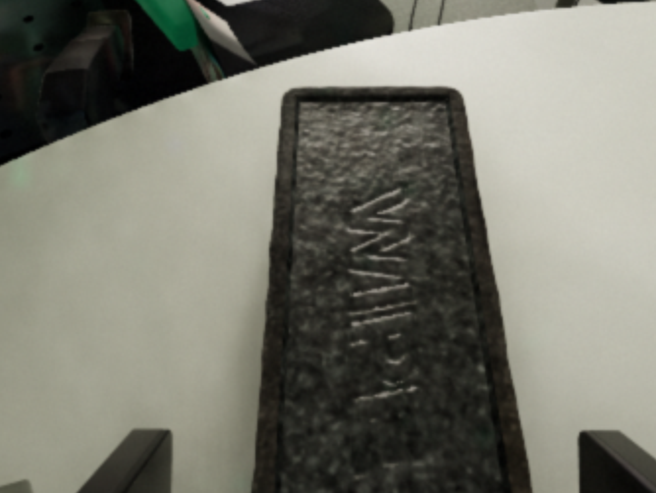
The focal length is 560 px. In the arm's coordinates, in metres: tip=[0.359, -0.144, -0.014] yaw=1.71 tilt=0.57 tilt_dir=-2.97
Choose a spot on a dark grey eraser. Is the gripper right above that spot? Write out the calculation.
Dark grey eraser: at (380, 240)
Where the gripper would land: (365, 482)
Offset right in the image ~ 0.004 m
Offset up in the image ~ 0.044 m
Image right, in the arm's axes = (cos(yaw), sin(yaw)) = (cos(1.71), sin(1.71)) = (-0.139, 0.990)
Image up, in the arm's axes = (-sin(yaw), cos(yaw)) = (-0.990, -0.139)
Move = offset right * image right + offset up * image up = 0.004 * (-0.139, 0.990) + 0.044 * (-0.990, -0.139) = (-0.044, -0.002) m
New position = tip + move = (0.359, -0.144) + (-0.044, -0.002) = (0.315, -0.146) m
Distance to move = sqrt((-0.044)**2 + (-0.002)**2) = 0.044 m
Lined up (within 0.02 m)? 0.044 >= 0.02, so no
